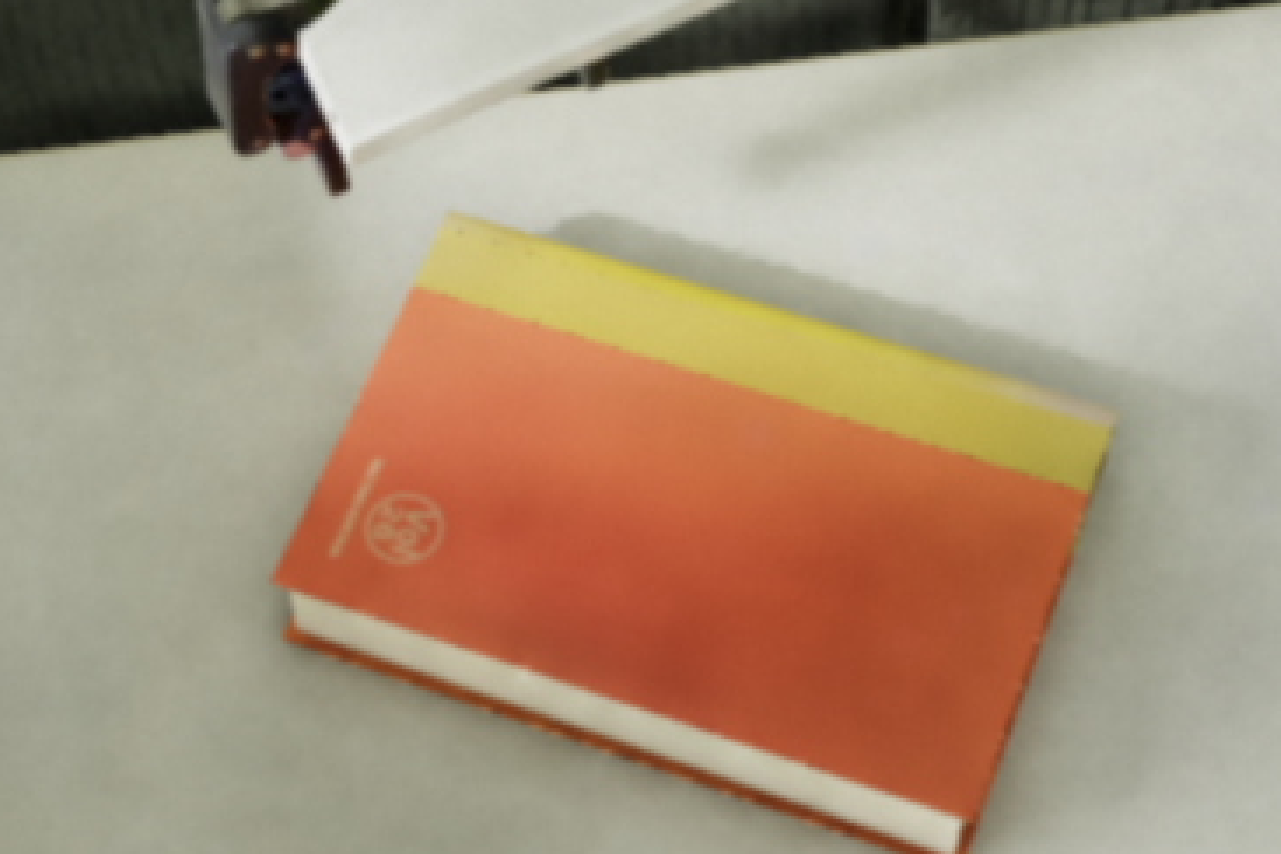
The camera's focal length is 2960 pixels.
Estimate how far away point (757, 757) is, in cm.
96.0
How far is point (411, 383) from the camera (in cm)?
101.9
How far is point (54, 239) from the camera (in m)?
1.114
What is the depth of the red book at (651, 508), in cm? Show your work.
Physical size ≈ 24.2 cm
Edges: (356, 406), (1041, 643)
Size in pixels = √((1041 - 356)² + (643 - 406)²) = 725 px
Depth = focal length · physical size / size in pixels = 2960 · 24.2 / 725 = 98.8 cm
